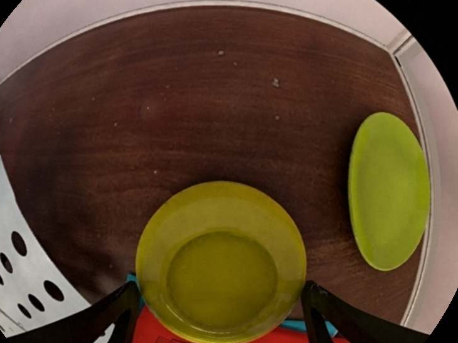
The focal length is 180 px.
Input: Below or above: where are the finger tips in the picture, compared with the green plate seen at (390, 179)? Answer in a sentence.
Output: In the picture, the finger tips are below the green plate seen at (390, 179).
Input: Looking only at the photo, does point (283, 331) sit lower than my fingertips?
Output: Yes.
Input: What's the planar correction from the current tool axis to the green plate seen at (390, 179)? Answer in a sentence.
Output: Aligning the claw with the green plate seen at (390, 179) in the tool frame takes 17.2 cm to the right and 4.3 cm up.
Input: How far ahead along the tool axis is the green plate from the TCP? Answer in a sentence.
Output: The axial distance from the jaws to the green plate is 6.1 cm.
